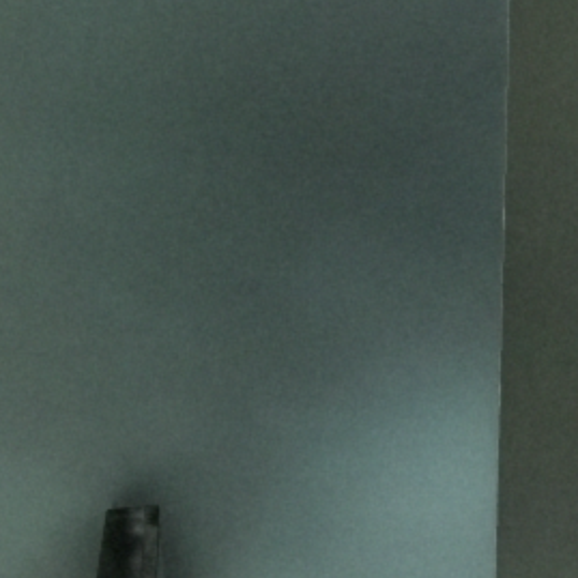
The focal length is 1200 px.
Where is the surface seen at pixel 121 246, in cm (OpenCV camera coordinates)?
(-2.1, -0.5, 15.1)

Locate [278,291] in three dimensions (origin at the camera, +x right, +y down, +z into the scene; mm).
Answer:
(-1, 0, 152)

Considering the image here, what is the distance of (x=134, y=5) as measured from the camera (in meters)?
0.144

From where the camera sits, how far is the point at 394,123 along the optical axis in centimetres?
14.7

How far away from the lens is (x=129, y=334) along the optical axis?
154 mm

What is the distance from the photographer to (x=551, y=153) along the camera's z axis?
30.9cm

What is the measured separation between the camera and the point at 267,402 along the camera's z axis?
156mm

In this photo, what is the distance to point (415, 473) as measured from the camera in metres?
0.158

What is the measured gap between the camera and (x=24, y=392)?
15.5 cm

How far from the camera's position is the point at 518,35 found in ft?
0.989

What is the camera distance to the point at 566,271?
316 millimetres
